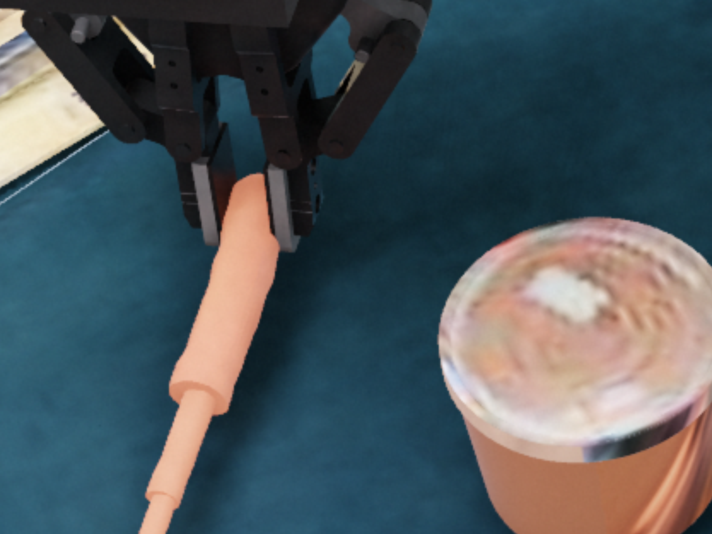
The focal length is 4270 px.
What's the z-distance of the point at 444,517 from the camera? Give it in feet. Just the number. 4.4
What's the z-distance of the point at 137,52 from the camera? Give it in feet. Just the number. 4.5
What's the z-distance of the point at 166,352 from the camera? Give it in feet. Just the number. 4.6
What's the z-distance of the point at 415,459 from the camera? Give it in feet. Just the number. 4.5
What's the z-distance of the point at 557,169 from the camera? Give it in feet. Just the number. 4.7
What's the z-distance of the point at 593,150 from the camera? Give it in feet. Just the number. 4.7
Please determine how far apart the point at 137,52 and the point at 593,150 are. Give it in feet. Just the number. 0.5
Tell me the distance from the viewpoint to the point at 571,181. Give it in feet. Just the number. 4.7
